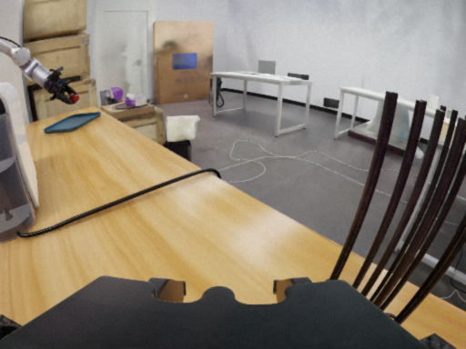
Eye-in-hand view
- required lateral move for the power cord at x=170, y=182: Left
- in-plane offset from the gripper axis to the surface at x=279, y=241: Right: 0.059 m, down: 0.022 m
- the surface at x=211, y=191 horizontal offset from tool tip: Left: 0.033 m
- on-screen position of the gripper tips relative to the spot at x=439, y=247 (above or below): Below
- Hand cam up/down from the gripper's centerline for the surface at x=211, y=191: Up
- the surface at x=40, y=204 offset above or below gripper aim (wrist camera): Up: 0.011 m
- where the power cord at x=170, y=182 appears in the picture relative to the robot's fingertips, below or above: Above
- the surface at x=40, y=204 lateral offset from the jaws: Left: 0.331 m
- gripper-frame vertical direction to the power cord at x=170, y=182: Up
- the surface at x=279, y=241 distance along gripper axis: 0.186 m
